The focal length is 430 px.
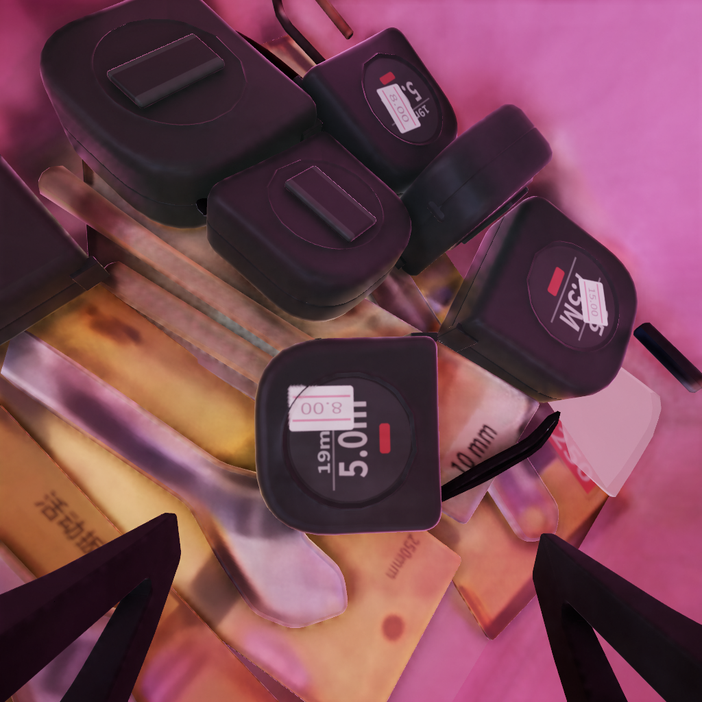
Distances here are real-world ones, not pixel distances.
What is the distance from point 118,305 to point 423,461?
13.7 centimetres

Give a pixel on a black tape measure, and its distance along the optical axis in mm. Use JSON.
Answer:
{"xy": [583, 302], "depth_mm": 201}

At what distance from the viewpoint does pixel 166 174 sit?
153 mm

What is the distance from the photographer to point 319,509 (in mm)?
146

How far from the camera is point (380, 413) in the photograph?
0.15 metres

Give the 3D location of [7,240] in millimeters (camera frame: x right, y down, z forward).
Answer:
(-113, -36, 141)

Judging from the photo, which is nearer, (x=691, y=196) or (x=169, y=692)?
(x=169, y=692)

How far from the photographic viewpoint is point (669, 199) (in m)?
0.19

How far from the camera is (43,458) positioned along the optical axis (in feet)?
0.53

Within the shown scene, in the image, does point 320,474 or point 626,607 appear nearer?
point 626,607

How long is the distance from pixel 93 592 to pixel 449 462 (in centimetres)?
14.8

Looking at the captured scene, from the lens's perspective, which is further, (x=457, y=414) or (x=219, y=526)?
(x=457, y=414)

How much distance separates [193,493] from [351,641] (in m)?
0.09

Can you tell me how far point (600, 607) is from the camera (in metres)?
0.08

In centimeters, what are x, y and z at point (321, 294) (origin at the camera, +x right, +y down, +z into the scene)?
(-1.1, -2.1, 15.9)

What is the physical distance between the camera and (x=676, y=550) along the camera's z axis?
0.613ft

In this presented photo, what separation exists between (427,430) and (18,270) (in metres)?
0.15

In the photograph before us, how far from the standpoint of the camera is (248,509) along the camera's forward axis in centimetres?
17.4
